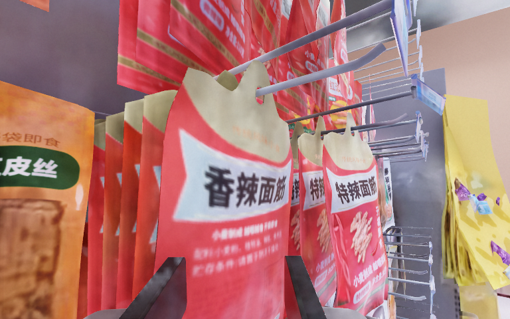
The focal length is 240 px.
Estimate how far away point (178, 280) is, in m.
0.091
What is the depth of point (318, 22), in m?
0.404
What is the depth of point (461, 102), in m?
1.017
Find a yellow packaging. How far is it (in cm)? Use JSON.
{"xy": [471, 142], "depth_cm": 101.2}
